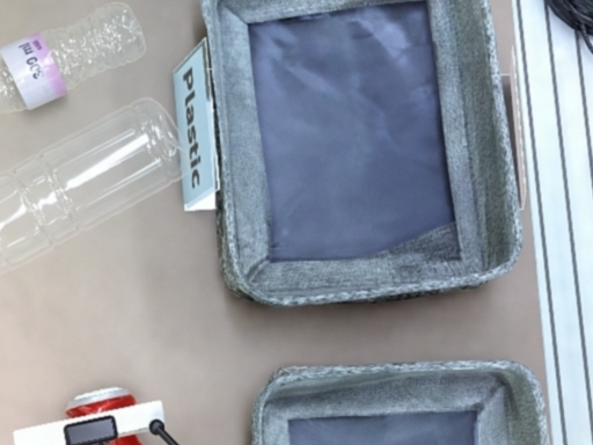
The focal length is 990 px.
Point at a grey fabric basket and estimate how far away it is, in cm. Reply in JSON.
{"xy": [331, 194], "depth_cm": 84.5}
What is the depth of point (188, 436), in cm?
81.0
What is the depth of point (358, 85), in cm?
86.1
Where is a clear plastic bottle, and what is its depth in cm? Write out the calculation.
Position in the image: (63, 180)
Edge pixels: (23, 159), (66, 240)
Size in the image = √((66 − 23)² + (240 − 159)²) = 92 px
True size ≈ 7.1 cm
Depth = focal length × true size ÷ size in the image = 990 × 7.1 ÷ 92 = 76.4 cm
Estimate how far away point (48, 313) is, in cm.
81.2
